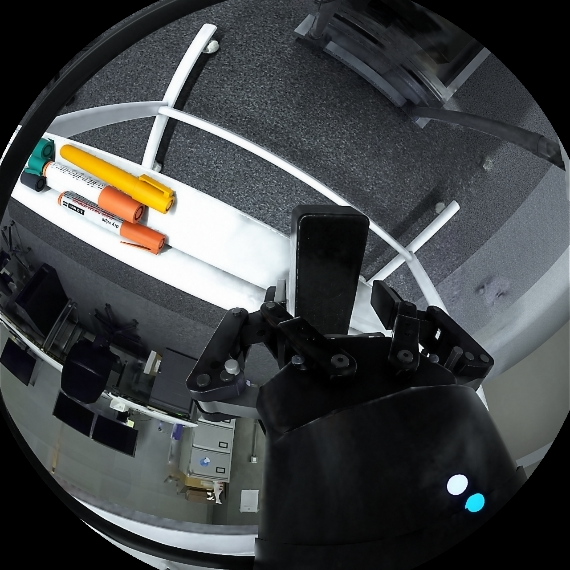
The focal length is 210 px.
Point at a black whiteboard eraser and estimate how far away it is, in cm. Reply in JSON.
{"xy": [343, 242], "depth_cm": 13.8}
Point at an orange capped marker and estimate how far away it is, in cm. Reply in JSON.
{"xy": [83, 187], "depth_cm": 11.1}
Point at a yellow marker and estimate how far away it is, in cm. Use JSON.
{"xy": [92, 163], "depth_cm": 10.2}
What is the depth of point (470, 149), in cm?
61.0
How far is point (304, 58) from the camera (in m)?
0.471
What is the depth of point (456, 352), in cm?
7.0
